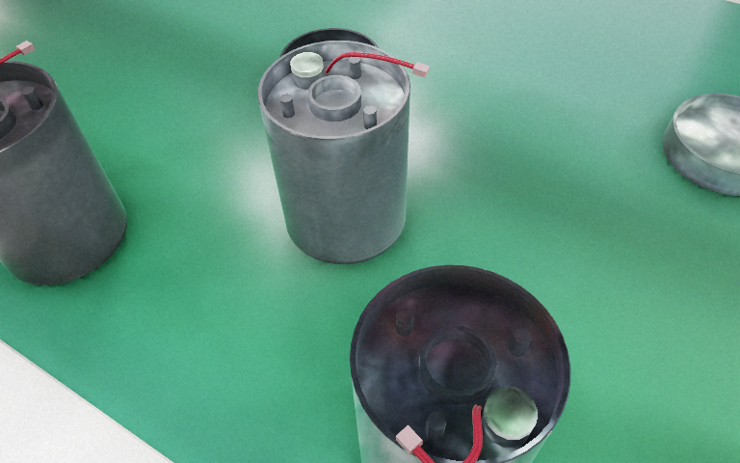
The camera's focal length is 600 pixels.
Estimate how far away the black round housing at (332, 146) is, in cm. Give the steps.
True span ≈ 9.7 cm
Opposite edges: (315, 259), (349, 40)
Span in the image = √((349 − 315)² + (259 − 40)²) = 222 px
Distance from the camera = focal length × true span / span in the image = 600 × 9.7 / 222 = 26.2 cm
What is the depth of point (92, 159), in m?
0.259
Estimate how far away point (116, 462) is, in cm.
22.2
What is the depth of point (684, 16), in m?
0.388
